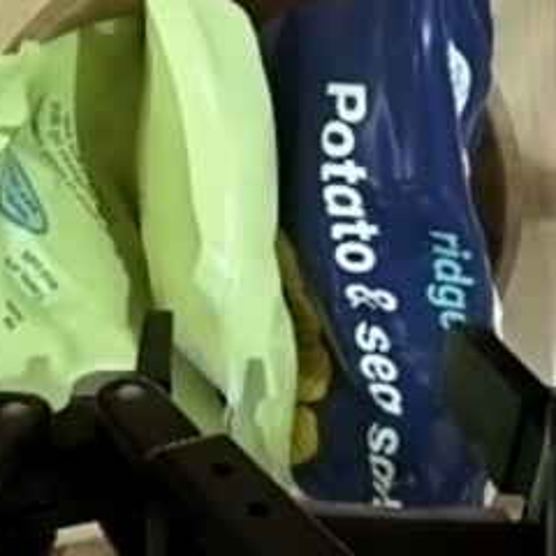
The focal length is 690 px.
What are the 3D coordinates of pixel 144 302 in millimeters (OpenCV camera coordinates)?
(-68, 12, 340)

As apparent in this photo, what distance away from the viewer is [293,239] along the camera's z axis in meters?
0.276

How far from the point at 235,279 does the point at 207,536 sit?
0.176 m

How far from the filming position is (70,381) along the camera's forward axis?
290mm

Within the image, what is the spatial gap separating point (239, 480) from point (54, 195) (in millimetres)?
253

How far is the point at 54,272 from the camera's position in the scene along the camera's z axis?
0.949 feet

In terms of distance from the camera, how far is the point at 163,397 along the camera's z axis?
11.3 centimetres

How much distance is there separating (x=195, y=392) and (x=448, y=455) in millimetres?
128

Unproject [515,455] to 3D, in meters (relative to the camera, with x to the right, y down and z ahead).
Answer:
(0.043, 0.033, 0.137)

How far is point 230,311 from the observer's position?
25.2 centimetres

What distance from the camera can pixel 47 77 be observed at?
30.8 centimetres

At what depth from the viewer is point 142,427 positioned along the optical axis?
104mm

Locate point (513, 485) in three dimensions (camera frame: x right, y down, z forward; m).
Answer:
(0.043, 0.039, 0.139)

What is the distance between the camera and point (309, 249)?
0.268 metres

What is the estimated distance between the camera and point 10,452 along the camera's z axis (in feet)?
0.312
